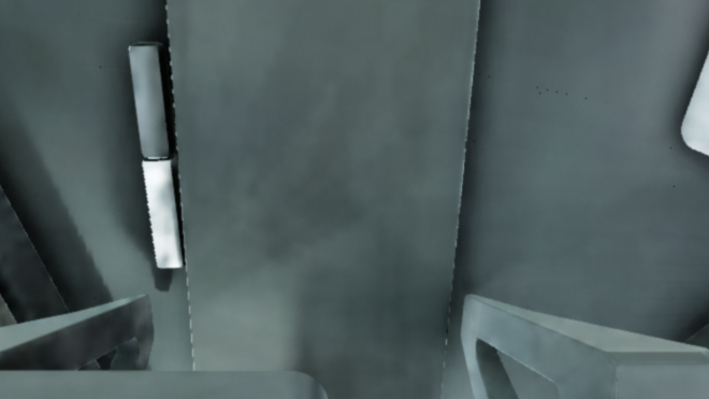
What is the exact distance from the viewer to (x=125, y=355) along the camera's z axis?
15.1 centimetres

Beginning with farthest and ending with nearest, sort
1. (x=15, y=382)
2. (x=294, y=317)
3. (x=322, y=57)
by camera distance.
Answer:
(x=294, y=317)
(x=322, y=57)
(x=15, y=382)

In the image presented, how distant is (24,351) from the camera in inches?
3.78

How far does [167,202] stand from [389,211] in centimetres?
6.0

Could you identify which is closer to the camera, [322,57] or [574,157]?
[322,57]

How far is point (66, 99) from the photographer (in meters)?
0.157

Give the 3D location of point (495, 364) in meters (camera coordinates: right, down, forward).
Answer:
(0.036, 0.043, 0.156)

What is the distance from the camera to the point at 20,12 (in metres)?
0.149

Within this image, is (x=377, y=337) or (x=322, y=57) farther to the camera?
(x=377, y=337)

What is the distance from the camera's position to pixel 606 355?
9.6 centimetres

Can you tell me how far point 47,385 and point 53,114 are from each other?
0.097 m

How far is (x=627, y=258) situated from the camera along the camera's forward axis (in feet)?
0.598

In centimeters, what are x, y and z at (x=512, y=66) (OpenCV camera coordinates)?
(4.1, -3.5, 16.2)

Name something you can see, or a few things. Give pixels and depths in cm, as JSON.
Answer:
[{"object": "small slim stick", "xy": [162, 183], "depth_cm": 15.6}]

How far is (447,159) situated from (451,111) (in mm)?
13

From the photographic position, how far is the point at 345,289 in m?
0.169

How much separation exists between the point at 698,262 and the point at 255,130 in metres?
0.137

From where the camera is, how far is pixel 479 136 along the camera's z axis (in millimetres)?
167
